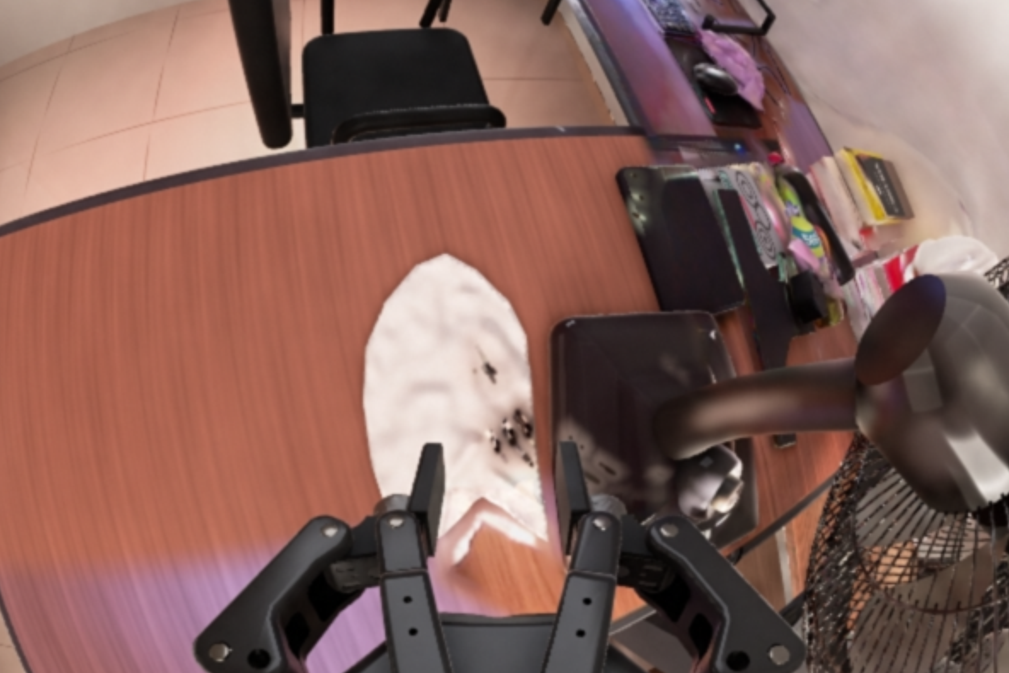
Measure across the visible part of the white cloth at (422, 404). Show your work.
True span: about 19.2 cm
Endpoints: (364, 411), (531, 393)
Span in pixels = sqrt((531 - 364)^2 + (411 - 393)^2) = 168 px
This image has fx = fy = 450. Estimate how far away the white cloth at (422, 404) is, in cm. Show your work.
Depth = focal length * true span / span in pixels = 450 * 19.2 / 168 = 51.4 cm
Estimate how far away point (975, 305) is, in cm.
14.5
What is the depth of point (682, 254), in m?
0.63
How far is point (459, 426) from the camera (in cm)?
48.5
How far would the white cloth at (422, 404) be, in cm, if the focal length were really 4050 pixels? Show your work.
Depth = focal length * true span / span in pixels = 4050 * 19.2 / 168 = 462.9 cm
